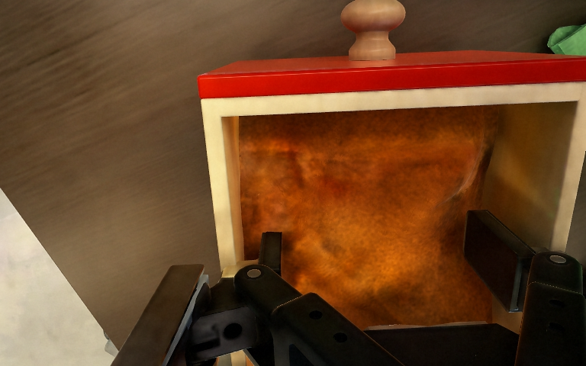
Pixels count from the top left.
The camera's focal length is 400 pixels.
Which of the wooden drawer box located at (521, 157) and the spot at (159, 17) is at the greater distance from the camera? Reply in plain English. Of the wooden drawer box located at (521, 157) and the spot at (159, 17), the one with the larger depth is the spot at (159, 17).
Does the spot at (64, 357) or the spot at (265, 162) sit farther from the camera? Reply in plain English. As for the spot at (64, 357) and the spot at (265, 162), the farther away is the spot at (64, 357).
Calculate the distance from the spot at (483, 119) to the wooden drawer box located at (521, 157). Reply in plain English. The direct distance between the spot at (483, 119) and the wooden drawer box located at (521, 157) works out to 2.0 cm.
